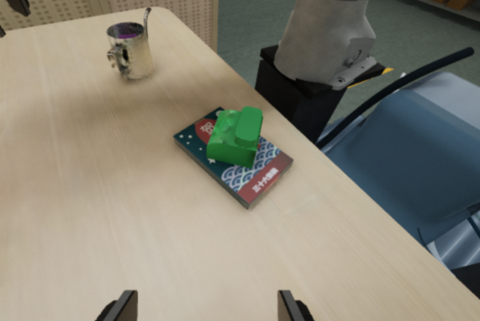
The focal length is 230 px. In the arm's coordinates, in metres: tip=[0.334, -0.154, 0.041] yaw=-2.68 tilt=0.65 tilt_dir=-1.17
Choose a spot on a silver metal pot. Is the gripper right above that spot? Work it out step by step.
Silver metal pot: at (129, 56)
Going straight down, the gripper lands at: (208, 309)
Gap right in the picture ~ -0.154 m
Gap up in the picture ~ 0.353 m
Picture right, in the arm's axes = (cos(yaw), sin(yaw)) = (cos(-2.68), sin(-2.68)) = (-0.895, -0.445)
Picture up, in the arm's axes = (-sin(yaw), cos(yaw)) = (0.445, -0.895)
Move = gap right * picture right + gap up * picture up = -0.154 * (-0.895, -0.445) + 0.353 * (0.445, -0.895) = (0.295, -0.247) m
Target = tip + move = (0.334, -0.154) + (0.295, -0.247) = (0.629, -0.401) m
Distance to move = sqrt(0.295**2 + (-0.247)**2) = 0.385 m
Lined up (within 0.02 m)? 0.385 >= 0.02, so no
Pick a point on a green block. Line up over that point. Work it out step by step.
Green block: at (226, 135)
Going straight down, the gripper lands at: (208, 309)
Gap right in the picture ~ 0.015 m
Gap up in the picture ~ 0.172 m
Picture right, in the arm's axes = (cos(yaw), sin(yaw)) = (cos(-2.68), sin(-2.68)) = (-0.895, -0.445)
Picture up, in the arm's axes = (-sin(yaw), cos(yaw)) = (0.445, -0.895)
Move = gap right * picture right + gap up * picture up = 0.015 * (-0.895, -0.445) + 0.172 * (0.445, -0.895) = (0.063, -0.161) m
Target = tip + move = (0.334, -0.154) + (0.063, -0.161) = (0.397, -0.315) m
Distance to move = sqrt(0.063**2 + (-0.161)**2) = 0.173 m
Lined up to begin with (within 0.02 m)? 0.173 >= 0.02, so no
